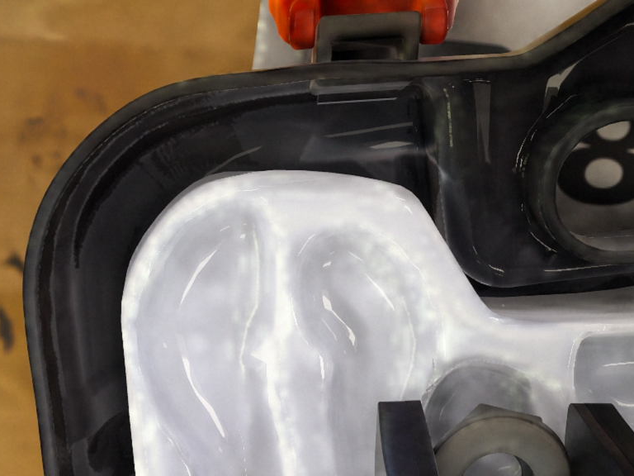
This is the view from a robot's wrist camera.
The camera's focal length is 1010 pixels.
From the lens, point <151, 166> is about 7.5 inches away.
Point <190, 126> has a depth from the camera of 7.3 inches.
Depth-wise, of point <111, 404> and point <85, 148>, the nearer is point <85, 148>.
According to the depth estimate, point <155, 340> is 7.0 inches from the camera.
